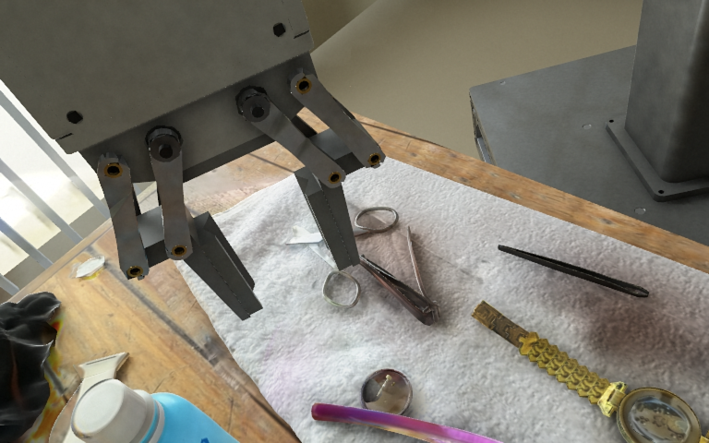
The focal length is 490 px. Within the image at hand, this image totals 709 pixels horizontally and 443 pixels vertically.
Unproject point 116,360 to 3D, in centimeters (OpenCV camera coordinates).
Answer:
(-15.9, 9.3, 32.6)

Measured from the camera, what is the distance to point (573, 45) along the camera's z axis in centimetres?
164.5

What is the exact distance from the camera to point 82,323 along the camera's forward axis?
36.5 centimetres

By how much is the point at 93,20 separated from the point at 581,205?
0.935 ft

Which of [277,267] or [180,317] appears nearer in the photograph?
[277,267]

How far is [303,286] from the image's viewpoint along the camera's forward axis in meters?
0.31

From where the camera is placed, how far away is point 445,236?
301 mm

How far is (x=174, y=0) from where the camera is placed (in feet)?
0.47

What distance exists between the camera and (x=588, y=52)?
1598 millimetres

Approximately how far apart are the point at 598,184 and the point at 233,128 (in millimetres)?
628

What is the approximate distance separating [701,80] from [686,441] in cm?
47.4

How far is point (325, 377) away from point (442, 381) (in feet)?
0.20

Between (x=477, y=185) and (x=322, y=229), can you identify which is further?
(x=477, y=185)

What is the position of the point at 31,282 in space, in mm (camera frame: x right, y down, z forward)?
(-276, 52, 415)

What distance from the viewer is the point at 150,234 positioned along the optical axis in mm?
205

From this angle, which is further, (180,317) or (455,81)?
(455,81)

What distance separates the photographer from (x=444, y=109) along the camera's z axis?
5.253 feet
